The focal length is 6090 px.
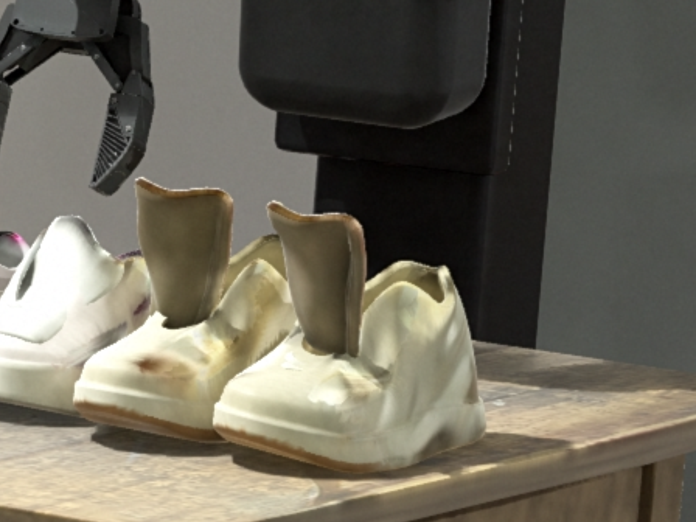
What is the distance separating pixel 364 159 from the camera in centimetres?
484.9

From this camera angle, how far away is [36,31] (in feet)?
14.108

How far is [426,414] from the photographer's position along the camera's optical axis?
4.026 meters

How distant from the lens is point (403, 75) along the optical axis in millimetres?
4703

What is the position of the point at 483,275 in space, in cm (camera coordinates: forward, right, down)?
(487.9, 10.9, 1.2)

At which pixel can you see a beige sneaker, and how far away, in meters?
[365,344], 4.008 meters

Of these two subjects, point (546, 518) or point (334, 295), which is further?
point (546, 518)

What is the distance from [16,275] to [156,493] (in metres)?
0.361

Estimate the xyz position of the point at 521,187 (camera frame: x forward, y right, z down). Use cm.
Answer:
(493.2, 14.0, -6.0)

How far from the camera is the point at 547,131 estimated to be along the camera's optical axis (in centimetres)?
497.2

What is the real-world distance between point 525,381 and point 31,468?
662 mm

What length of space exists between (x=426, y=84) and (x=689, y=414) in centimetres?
47.7

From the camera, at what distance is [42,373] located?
4.033 metres

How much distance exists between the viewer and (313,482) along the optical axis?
390.0cm

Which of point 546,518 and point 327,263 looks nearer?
point 327,263

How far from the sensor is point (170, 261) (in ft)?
13.198

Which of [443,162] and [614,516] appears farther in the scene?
[443,162]

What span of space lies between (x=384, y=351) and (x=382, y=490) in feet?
0.478
